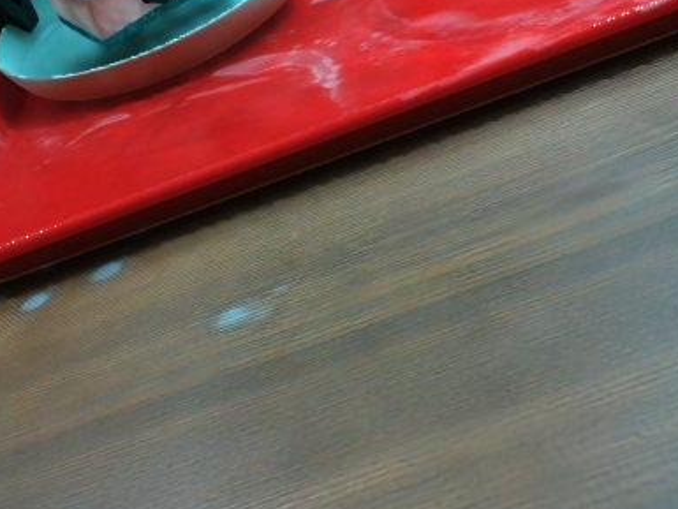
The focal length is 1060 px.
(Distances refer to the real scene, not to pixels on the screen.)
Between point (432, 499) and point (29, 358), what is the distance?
16.3 centimetres

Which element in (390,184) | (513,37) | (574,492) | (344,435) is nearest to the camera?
(574,492)

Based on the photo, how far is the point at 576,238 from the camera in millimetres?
284

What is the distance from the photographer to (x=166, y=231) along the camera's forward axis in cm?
37.9

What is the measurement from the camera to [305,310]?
0.982 ft

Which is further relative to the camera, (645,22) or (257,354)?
(645,22)

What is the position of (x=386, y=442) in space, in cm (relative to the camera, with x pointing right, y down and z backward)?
(1.1, 4.3, -23.8)

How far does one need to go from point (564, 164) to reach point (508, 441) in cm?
12.2

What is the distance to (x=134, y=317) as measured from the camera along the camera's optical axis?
0.331 metres

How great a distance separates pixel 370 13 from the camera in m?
0.508

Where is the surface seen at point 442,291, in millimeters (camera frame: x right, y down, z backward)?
(28, 10, -284)

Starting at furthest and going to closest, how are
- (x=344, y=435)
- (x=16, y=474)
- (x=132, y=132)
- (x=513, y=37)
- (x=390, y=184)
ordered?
(x=132, y=132) → (x=513, y=37) → (x=390, y=184) → (x=16, y=474) → (x=344, y=435)

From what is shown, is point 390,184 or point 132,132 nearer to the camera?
point 390,184

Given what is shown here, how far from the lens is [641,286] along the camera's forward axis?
0.256 metres

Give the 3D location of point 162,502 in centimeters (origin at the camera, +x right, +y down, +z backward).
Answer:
(-4.1, 5.8, -24.7)

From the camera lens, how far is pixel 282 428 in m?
0.256

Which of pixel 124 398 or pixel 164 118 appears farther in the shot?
pixel 164 118

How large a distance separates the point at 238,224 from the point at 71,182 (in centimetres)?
11.7

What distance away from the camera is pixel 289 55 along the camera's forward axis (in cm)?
49.5

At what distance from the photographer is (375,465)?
0.233 metres

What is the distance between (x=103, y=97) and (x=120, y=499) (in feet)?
1.067

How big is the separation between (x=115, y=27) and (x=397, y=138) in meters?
0.209

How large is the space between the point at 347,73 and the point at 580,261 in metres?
0.199
